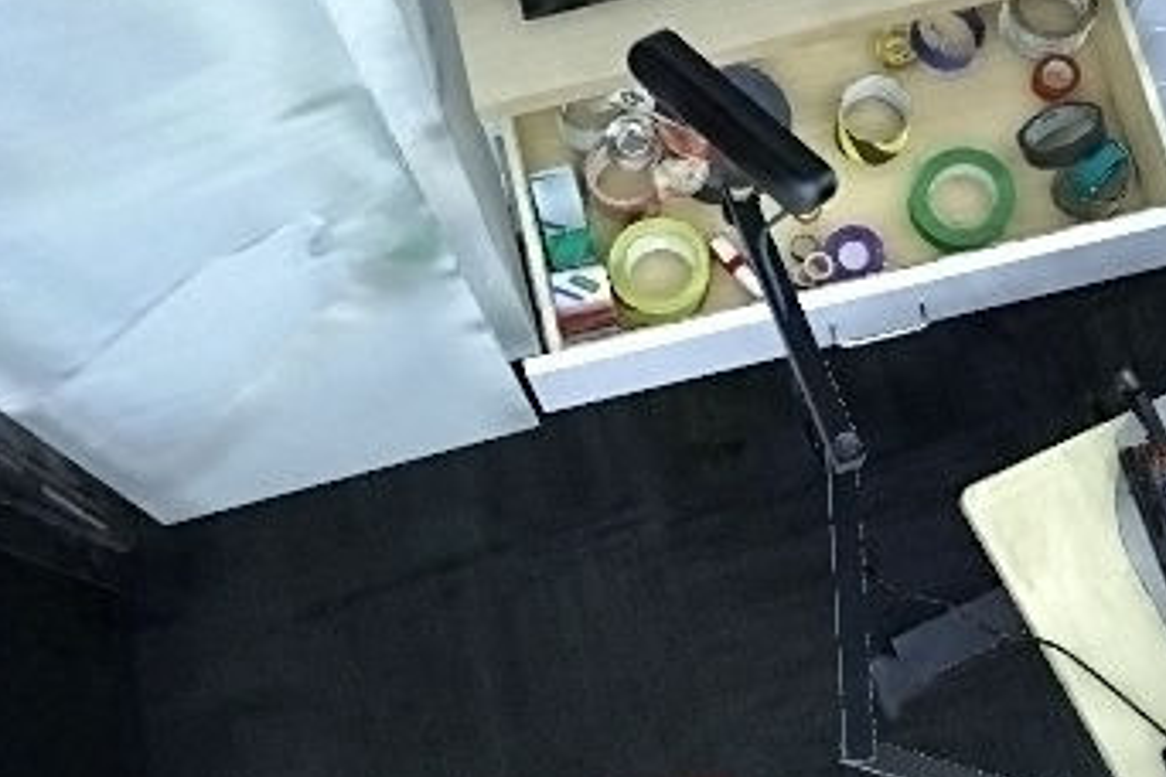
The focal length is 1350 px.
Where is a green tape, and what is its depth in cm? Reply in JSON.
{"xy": [980, 168], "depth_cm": 153.6}
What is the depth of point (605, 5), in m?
1.463
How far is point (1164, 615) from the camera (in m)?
1.271
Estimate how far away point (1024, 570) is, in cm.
129.6
